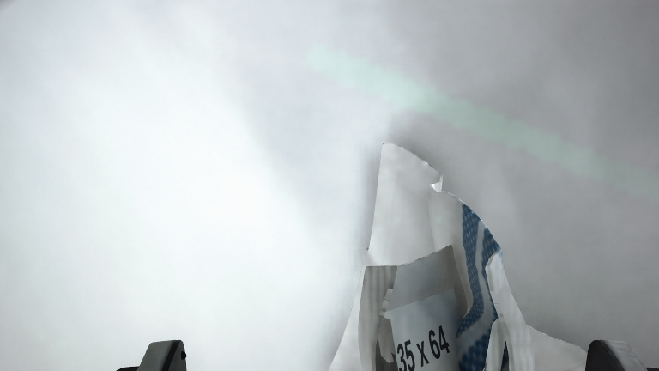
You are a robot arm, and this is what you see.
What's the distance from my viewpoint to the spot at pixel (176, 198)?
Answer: about 8.8 inches
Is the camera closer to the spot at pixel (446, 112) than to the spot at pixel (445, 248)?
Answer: no
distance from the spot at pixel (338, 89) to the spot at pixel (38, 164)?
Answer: about 3.6 inches
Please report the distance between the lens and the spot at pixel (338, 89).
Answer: about 8.3 inches
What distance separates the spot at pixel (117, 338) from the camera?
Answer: about 9.5 inches
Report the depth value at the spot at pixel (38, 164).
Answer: about 8.7 inches
